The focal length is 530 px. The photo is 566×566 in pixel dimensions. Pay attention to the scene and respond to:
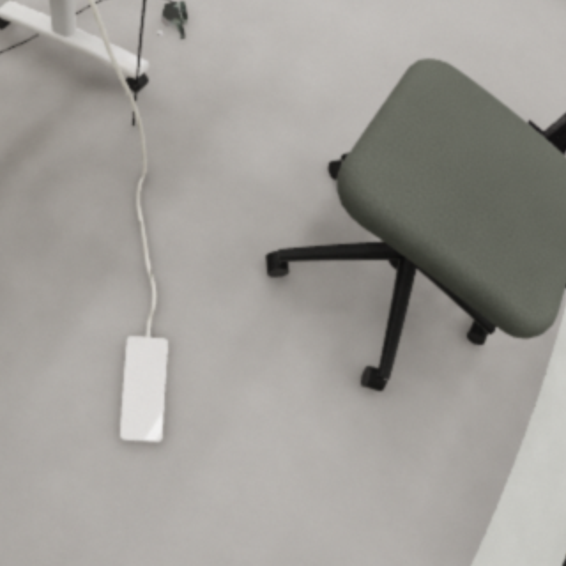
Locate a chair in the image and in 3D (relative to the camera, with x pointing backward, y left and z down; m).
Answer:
(501, 237), at (-0.847, -0.370, -0.088)

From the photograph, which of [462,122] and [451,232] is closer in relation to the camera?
[451,232]

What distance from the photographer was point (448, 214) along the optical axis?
0.828 metres

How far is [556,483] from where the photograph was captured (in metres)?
1.242

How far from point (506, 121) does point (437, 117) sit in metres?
0.180

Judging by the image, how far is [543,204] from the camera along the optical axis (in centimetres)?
91.6

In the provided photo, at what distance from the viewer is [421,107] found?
2.976 ft

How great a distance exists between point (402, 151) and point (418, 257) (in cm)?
18.3

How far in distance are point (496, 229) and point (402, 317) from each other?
35.4 cm

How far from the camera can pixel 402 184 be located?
0.822 m

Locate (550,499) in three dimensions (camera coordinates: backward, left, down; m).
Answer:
(-1.220, -0.746, 0.557)

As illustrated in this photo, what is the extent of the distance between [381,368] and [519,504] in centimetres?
55.9

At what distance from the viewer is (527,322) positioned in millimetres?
808

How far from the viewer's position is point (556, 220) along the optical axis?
0.912 m

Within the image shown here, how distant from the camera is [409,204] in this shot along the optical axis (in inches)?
31.94

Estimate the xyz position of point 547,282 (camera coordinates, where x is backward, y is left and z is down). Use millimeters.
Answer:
(-847, -462, -19)
